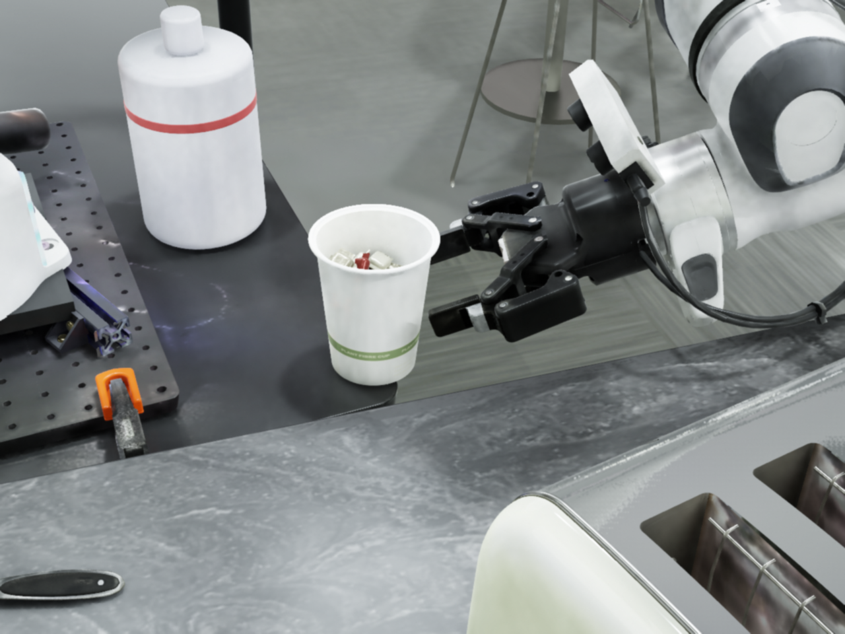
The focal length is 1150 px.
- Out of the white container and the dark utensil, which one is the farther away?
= white container
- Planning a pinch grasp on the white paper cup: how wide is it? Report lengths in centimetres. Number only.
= 7.4
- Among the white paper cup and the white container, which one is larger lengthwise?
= white container
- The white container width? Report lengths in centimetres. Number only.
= 10.5
